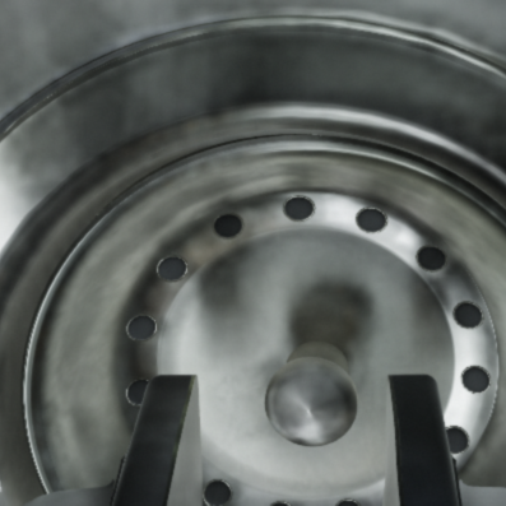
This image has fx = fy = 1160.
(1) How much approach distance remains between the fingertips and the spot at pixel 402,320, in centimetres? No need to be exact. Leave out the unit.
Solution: 2
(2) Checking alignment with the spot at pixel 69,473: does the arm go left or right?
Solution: left
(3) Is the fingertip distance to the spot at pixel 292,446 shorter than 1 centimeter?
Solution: no
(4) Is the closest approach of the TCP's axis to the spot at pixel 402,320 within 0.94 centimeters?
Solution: no
